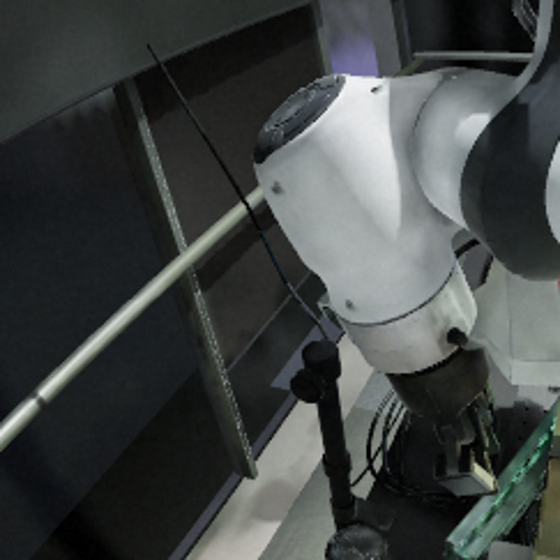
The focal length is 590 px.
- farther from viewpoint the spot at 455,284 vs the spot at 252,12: The spot at 252,12.
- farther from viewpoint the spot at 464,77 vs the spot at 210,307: The spot at 210,307.
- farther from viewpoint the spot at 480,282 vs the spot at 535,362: The spot at 480,282.
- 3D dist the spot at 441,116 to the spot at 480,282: 66.9 cm.
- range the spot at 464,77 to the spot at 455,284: 12.7 cm.
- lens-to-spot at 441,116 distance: 30.8 cm.
